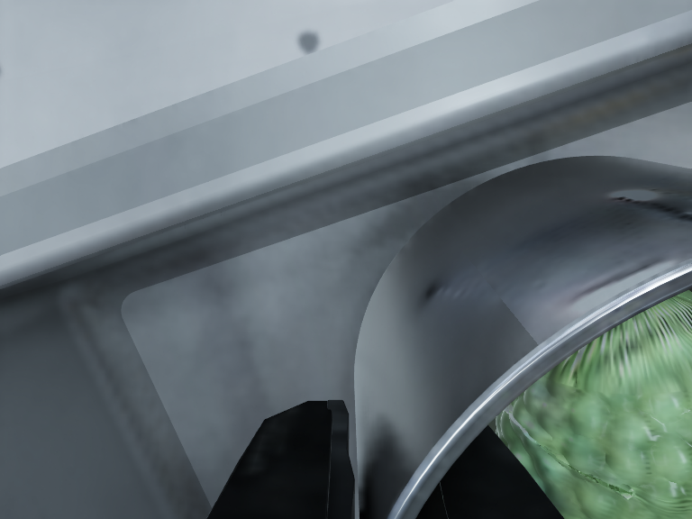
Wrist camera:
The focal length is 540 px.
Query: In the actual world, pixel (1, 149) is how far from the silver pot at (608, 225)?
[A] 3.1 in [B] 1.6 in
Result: [A] 3.1 in
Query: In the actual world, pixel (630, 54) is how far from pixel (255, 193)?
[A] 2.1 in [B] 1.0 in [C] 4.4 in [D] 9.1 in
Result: [A] 2.1 in
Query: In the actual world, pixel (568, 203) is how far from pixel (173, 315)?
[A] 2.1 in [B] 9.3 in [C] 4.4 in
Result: [C] 4.4 in
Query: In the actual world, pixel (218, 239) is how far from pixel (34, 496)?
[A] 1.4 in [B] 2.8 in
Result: [B] 2.8 in
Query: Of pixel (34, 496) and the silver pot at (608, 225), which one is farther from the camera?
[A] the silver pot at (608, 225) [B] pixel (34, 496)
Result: [B] pixel (34, 496)
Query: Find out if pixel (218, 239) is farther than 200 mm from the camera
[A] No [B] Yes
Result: [A] No
